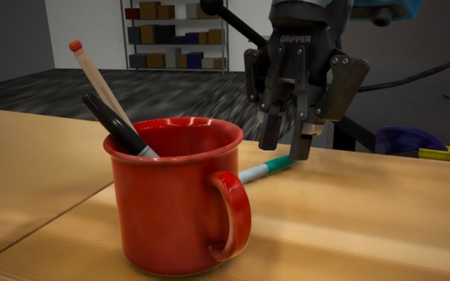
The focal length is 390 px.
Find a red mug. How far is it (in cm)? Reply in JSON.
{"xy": [204, 199], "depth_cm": 22.9}
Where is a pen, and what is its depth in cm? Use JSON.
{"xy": [117, 108], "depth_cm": 25.7}
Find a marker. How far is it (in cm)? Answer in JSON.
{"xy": [249, 174], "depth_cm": 37.2}
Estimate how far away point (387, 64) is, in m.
1.39
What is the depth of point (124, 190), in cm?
23.3
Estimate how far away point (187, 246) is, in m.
0.23
